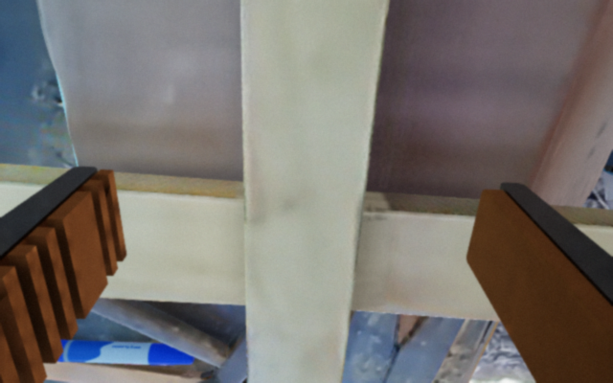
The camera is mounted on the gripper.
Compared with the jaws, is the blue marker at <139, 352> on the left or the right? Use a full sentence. The side of the gripper that the blue marker at <139, 352> is on is the left.
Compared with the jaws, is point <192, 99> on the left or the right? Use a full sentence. The side of the gripper that point <192, 99> is on is the left.
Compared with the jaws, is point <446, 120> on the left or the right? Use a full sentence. The side of the gripper that point <446, 120> is on is the right.
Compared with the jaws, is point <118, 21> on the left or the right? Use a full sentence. The side of the gripper that point <118, 21> is on is the left.
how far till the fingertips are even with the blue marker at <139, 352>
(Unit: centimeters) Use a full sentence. The axial distance from the jaws to the blue marker at <139, 352> is 23.0 cm.
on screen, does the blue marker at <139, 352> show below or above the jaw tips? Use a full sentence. In the frame, the blue marker at <139, 352> is below the jaw tips.
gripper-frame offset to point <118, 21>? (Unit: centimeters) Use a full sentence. It's 6.0 cm to the left, 2.4 cm up and 8.9 cm forward.
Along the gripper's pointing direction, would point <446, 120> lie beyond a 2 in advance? yes
